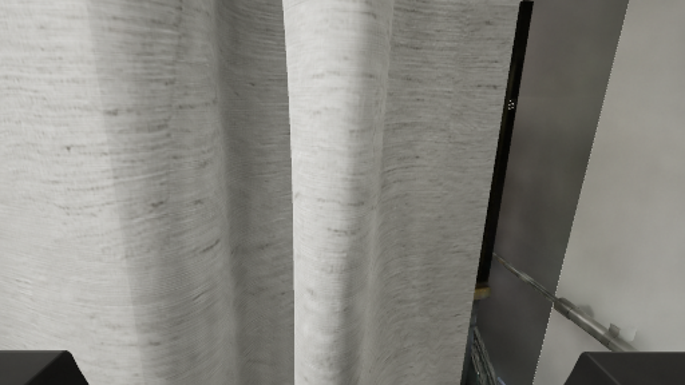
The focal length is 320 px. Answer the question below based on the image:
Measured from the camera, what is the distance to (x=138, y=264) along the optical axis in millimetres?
136

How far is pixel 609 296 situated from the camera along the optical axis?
0.830 meters

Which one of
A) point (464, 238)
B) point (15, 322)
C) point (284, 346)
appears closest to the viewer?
point (15, 322)

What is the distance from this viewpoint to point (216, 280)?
16.4 cm

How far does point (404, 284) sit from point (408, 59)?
0.187 meters

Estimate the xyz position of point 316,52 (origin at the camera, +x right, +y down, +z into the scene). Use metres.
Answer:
(-0.009, -0.049, 0.112)

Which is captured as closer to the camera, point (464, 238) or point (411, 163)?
point (411, 163)

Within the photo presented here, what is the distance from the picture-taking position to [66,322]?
14.6 centimetres

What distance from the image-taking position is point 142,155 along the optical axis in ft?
0.413

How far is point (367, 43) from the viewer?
0.110 metres

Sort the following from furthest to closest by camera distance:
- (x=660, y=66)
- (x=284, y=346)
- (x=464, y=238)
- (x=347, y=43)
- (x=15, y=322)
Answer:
(x=660, y=66) > (x=464, y=238) > (x=284, y=346) > (x=15, y=322) > (x=347, y=43)

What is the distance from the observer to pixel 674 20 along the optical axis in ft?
2.207

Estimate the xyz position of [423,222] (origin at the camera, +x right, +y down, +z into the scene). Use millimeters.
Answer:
(69, 26, 273)

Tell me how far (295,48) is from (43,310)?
0.167 m

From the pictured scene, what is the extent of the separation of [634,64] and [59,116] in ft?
3.449

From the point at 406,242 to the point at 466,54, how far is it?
0.506ft

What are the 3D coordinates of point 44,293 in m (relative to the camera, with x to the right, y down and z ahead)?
(-0.136, 0.046, 0.146)

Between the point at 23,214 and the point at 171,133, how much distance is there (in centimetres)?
7.7

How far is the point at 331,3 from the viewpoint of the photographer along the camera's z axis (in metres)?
0.106

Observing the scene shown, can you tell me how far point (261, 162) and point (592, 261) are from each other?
1.013 m

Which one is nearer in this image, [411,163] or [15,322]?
[15,322]

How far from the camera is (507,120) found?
1.015 m
